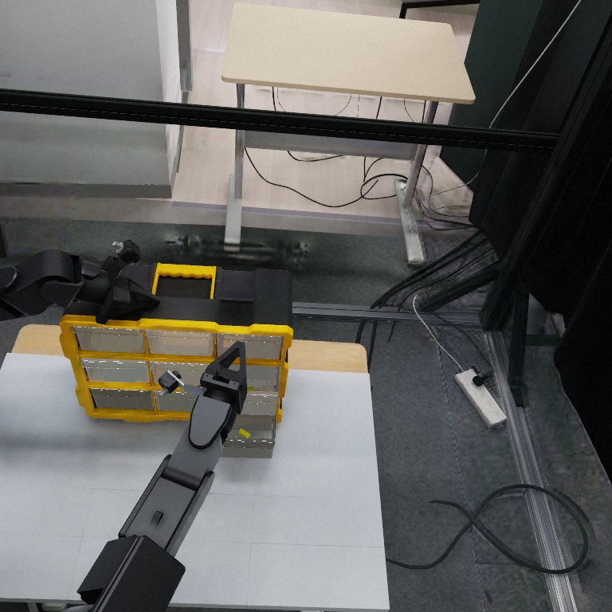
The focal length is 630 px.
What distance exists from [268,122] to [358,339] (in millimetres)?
878

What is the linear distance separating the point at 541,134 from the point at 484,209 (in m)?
0.790

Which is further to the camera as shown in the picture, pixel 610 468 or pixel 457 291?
pixel 457 291

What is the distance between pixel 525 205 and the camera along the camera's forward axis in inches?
96.05

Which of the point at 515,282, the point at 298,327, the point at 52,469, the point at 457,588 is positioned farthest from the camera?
the point at 298,327

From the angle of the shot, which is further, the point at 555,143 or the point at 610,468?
the point at 610,468

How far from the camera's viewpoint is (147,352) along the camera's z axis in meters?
1.144

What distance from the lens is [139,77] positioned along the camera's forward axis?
2334mm

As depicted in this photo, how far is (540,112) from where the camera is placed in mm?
2239

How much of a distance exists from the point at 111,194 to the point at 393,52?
1297mm

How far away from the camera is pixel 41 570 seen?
3.571 feet

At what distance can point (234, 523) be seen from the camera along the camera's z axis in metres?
1.177

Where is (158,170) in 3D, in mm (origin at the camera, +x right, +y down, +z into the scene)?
(-617, -567, 2645)

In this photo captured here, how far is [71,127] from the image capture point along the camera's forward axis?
8.062 ft

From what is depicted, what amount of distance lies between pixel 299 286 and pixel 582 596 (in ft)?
4.548

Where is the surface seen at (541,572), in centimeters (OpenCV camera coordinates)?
(67.5, 76.4, 181.5)

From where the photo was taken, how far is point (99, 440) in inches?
49.70
